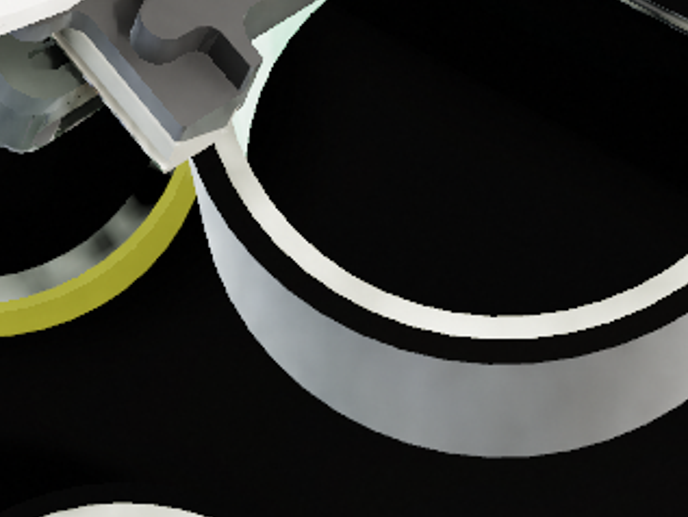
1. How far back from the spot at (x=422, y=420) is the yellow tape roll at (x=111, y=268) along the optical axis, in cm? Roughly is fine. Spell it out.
fifteen centimetres
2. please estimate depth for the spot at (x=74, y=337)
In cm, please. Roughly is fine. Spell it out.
seventy centimetres
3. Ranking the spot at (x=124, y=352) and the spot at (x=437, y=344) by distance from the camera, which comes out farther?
the spot at (x=124, y=352)
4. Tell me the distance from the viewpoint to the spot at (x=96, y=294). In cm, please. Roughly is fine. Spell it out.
sixty-nine centimetres
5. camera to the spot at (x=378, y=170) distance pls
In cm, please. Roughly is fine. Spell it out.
seventy centimetres
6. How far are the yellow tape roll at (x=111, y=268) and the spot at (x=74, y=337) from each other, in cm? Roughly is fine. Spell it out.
two centimetres
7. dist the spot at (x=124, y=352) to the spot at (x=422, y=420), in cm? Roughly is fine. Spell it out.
seventeen centimetres
